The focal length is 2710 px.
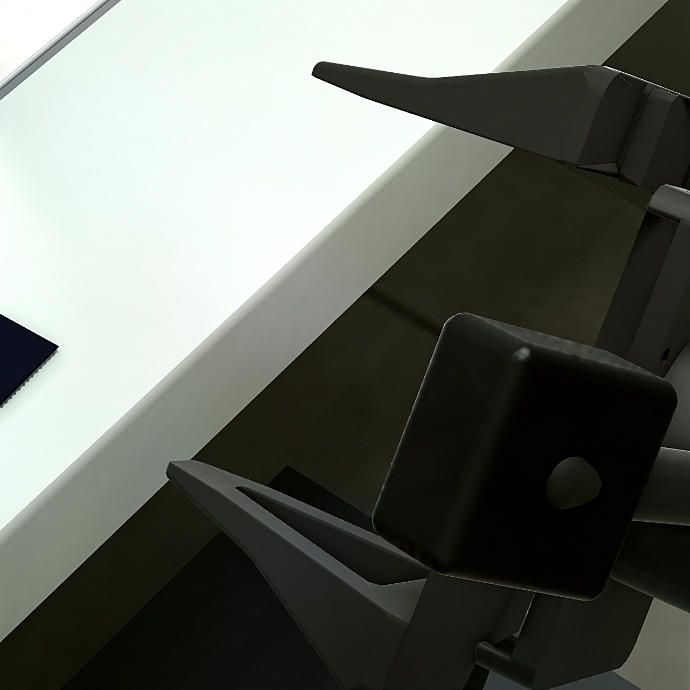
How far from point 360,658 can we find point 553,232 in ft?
4.103

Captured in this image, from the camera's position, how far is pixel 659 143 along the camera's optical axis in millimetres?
542

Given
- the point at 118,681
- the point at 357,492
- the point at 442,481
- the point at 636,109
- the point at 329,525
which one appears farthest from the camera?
the point at 357,492

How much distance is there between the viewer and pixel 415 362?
171.4 centimetres

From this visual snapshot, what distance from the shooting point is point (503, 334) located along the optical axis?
454 millimetres

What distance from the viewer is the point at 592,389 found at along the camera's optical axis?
0.458 meters

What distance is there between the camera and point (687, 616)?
5.183 feet

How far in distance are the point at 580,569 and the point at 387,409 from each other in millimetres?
1220

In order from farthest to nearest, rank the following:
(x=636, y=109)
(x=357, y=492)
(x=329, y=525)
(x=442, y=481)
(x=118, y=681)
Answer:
1. (x=357, y=492)
2. (x=118, y=681)
3. (x=329, y=525)
4. (x=636, y=109)
5. (x=442, y=481)

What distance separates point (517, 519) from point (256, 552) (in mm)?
118

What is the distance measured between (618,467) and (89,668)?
1.053 m

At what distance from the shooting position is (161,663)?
1.492 m

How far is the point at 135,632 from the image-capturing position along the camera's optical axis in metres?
1.506

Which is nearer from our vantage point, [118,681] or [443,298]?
[118,681]

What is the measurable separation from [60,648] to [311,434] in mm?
211

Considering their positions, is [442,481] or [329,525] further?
[329,525]

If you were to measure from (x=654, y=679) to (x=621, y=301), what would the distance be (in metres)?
1.011

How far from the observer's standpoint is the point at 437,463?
1.498 feet

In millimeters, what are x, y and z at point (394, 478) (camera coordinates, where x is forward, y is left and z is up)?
(464, -8, -23)

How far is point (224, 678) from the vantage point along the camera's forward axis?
1.483 metres

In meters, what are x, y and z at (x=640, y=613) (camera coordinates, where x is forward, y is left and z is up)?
(0.581, -0.063, -0.058)

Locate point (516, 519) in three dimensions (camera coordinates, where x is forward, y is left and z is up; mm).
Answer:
(458, -29, -29)

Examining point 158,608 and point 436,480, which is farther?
point 158,608
